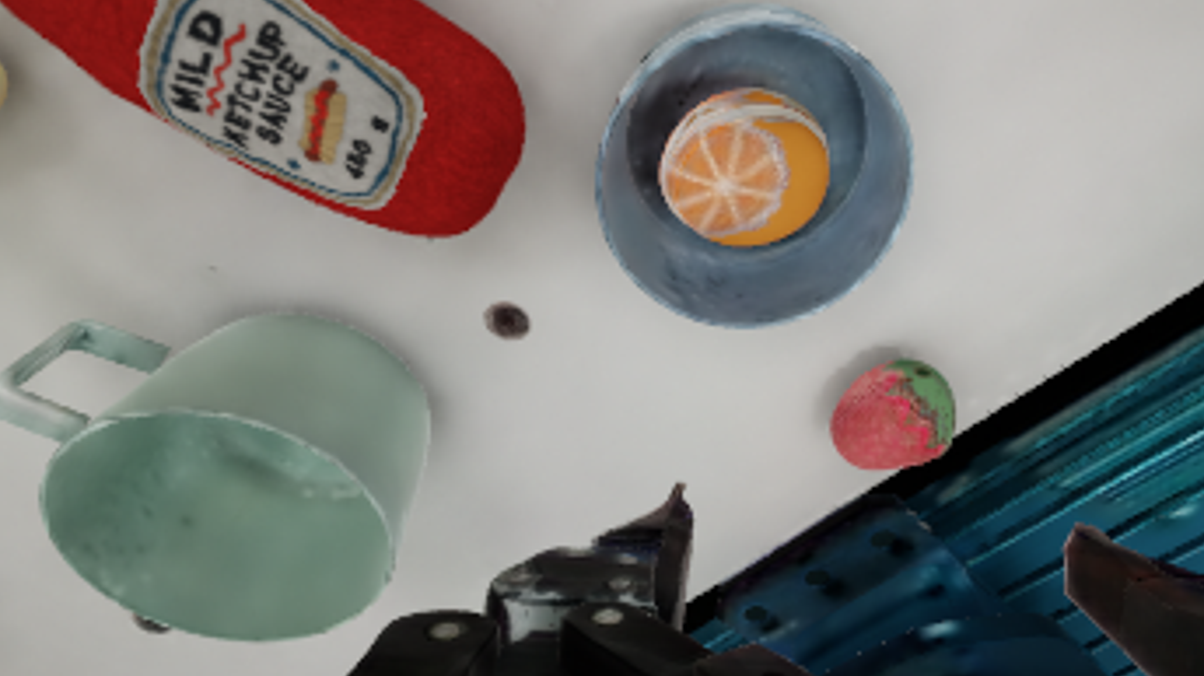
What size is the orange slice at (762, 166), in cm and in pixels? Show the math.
True span ~ 6.1 cm
Edge pixels: (661, 166), (828, 166)
Span in the image = 828 - 661 = 167 px
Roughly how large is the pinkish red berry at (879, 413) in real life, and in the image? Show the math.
True span ~ 5.5 cm
Edge pixels: (833, 413), (954, 413)
Span in the image = 954 - 833 = 121 px
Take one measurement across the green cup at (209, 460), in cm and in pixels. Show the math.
True span ~ 13.0 cm
Edge pixels: (205, 337), (216, 637)
Span in the image = sqrt((216 - 205)**2 + (637 - 337)**2) = 300 px
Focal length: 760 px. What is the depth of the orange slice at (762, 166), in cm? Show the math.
Distance = focal length * true span / span in the image = 760 * 6.1 / 167 = 27.8 cm
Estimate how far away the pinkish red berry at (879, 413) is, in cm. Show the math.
Distance = focal length * true span / span in the image = 760 * 5.5 / 121 = 34.5 cm
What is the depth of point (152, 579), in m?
0.322
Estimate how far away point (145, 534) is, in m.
0.327
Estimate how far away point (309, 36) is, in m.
0.224
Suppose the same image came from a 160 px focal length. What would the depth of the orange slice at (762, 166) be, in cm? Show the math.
Distance = focal length * true span / span in the image = 160 * 6.1 / 167 = 5.8 cm
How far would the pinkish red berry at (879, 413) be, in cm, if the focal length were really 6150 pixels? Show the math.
Distance = focal length * true span / span in the image = 6150 * 5.5 / 121 = 279.5 cm
